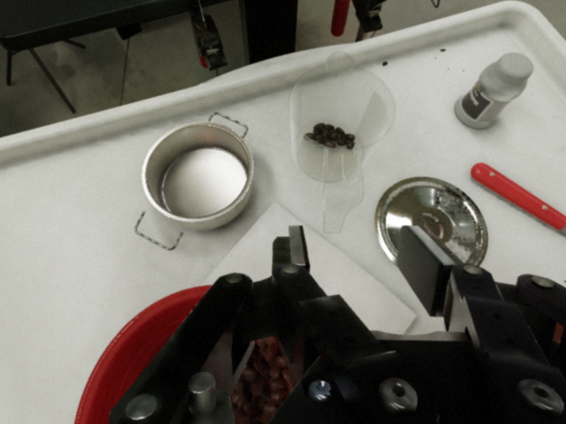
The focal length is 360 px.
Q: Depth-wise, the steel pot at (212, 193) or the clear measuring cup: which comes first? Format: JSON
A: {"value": "clear measuring cup"}
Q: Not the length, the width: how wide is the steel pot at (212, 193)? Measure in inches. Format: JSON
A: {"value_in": 3.7}
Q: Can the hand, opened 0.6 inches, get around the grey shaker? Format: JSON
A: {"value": false}
